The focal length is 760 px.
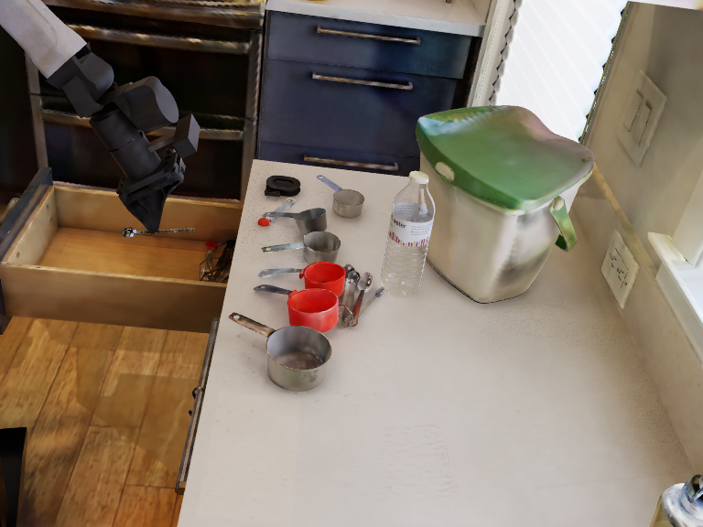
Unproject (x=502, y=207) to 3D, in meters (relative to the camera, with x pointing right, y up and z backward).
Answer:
(0.211, 0.078, -1.065)

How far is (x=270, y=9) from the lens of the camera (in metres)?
2.403

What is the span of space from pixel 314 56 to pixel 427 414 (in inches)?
69.44

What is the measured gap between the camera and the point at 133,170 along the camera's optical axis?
3.741 ft

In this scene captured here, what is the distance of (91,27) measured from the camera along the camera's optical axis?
2.310 m

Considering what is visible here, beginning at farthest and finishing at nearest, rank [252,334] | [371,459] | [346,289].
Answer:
[346,289]
[252,334]
[371,459]

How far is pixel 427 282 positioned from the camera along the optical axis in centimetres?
123.4

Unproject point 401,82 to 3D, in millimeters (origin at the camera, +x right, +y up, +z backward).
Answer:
(168, 610, -2579)

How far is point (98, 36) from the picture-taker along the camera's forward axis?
2321 mm

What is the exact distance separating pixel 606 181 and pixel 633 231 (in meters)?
0.169

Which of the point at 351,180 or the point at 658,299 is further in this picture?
the point at 351,180

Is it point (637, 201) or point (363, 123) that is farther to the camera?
point (363, 123)

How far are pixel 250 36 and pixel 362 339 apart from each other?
157.5cm

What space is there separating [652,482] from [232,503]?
51.4cm

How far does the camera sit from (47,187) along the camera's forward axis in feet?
4.706

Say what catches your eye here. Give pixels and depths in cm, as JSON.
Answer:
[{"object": "water bottle", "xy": [405, 275], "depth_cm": 116.0}, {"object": "metal measuring cup", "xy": [315, 252], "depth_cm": 120.5}, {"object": "green-lidded white bin", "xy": [513, 228], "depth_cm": 109.1}, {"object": "large steel measuring cup", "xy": [307, 348], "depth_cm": 104.9}, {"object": "drawer", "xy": [319, 105], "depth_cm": 261.3}]

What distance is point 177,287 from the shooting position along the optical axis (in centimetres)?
125.8

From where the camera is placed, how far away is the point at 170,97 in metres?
1.115
